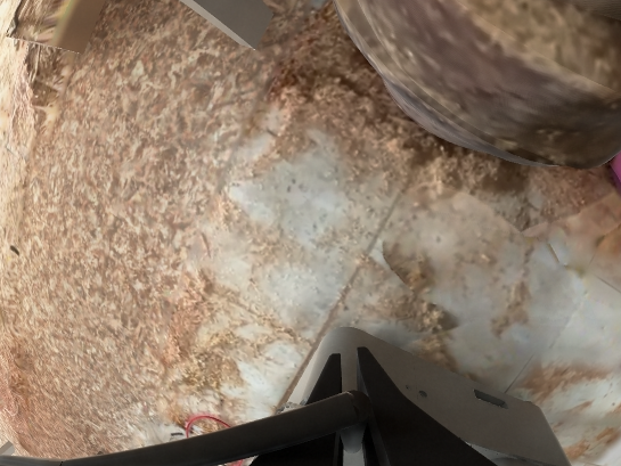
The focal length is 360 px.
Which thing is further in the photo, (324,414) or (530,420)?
(530,420)

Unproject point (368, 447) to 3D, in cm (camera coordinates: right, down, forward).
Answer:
(1.5, 5.8, 8.4)

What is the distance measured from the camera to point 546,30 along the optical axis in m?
0.12

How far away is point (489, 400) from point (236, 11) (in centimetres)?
76.7

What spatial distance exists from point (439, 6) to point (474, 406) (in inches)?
21.77

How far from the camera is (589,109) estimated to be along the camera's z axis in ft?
0.49

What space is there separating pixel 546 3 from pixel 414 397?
18.95 inches

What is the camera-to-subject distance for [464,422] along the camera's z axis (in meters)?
0.43

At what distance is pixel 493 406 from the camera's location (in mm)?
500

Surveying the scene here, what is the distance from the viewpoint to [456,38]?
15.9 cm

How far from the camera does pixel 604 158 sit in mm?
233

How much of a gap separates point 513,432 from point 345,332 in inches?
12.94

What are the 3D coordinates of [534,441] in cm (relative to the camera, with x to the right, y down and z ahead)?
(35.7, 34.2, 42.8)

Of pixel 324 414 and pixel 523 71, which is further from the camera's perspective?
pixel 523 71

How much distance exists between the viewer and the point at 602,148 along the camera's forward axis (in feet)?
0.70

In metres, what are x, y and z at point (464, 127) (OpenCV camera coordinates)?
(0.129, -0.090, 0.272)

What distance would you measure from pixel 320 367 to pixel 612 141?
442mm

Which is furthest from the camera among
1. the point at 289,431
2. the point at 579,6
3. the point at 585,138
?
the point at 585,138

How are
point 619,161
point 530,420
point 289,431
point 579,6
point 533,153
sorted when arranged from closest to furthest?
point 289,431 < point 579,6 < point 533,153 < point 619,161 < point 530,420

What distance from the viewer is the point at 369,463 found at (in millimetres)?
80

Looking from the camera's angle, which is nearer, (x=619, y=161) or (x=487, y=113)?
(x=487, y=113)

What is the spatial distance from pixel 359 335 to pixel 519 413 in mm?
331

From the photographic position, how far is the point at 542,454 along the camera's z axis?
0.40 meters
